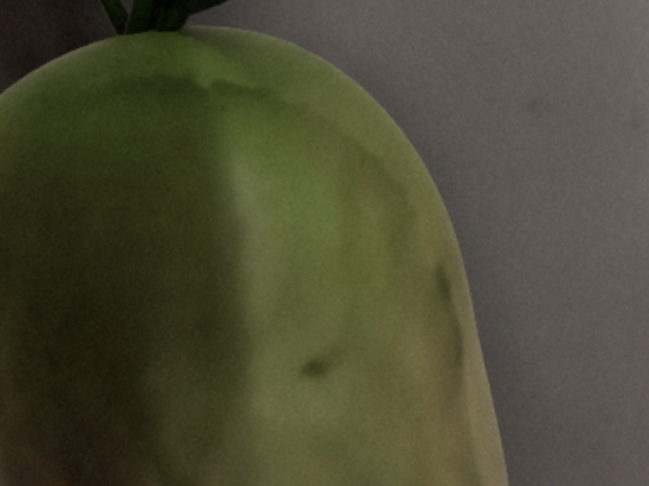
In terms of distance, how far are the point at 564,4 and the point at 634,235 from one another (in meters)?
0.028

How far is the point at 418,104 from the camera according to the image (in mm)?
102

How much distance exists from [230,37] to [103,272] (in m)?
0.020

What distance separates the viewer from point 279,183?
0.058 m

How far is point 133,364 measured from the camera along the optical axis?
0.193ft

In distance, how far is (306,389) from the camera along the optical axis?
61 mm

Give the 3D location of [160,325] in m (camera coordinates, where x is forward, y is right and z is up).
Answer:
(0.058, -0.011, -0.005)

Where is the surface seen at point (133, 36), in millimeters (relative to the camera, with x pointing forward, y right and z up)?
(66, -14, 15)

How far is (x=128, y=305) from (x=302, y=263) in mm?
11

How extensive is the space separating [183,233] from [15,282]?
12 millimetres

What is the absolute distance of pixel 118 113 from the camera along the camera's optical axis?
5.8cm

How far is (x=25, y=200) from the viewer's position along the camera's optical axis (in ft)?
0.191

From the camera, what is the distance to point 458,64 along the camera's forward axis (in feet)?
0.330

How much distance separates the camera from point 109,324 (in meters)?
0.058

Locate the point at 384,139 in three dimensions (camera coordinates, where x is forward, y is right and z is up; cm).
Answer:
(6.5, 0.4, 0.7)

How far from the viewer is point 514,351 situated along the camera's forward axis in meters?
0.110

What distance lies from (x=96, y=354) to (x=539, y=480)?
74 millimetres
